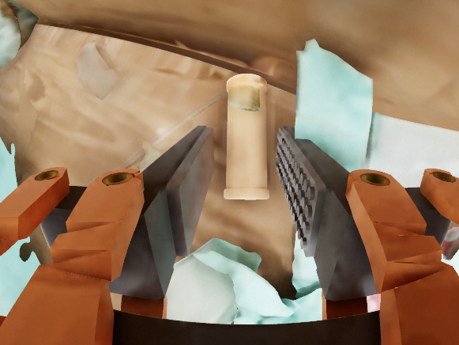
<question>In the gripper's own coordinates, how far up or down is the spot at (35, 76) from its approach axis?</question>
<answer>Up: 4.9 cm.</answer>
<question>In this wrist-cam shot, is the small sheer scrap at (95, 79) right of the fingers? Return a boolean.</question>
<answer>False</answer>
<question>fingers -> the spot at (203, 79): lateral, vertical, depth?</question>
<answer>Left: 2.4 cm, up: 3.1 cm and forward: 3.8 cm.</answer>
<question>Tell me the end-effector-frame translation to the spot at (223, 73).</question>
<answer>Left: 1.2 cm, up: 3.4 cm and forward: 3.9 cm.</answer>
<question>Which way is the spot at (35, 76) from the gripper, left or right?</question>
<answer>Left.</answer>
<question>In this picture, how far from the camera is the small sheer scrap at (95, 79)?</question>
<answer>14.8 cm.</answer>
